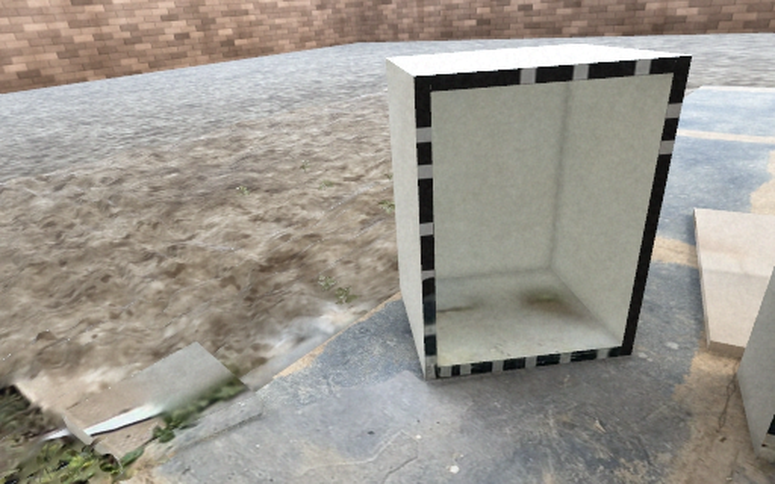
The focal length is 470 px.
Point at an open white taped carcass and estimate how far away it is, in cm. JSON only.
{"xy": [485, 177], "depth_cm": 87.9}
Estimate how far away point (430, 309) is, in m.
0.68
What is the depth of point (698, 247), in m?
1.02
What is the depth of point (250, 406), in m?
0.69
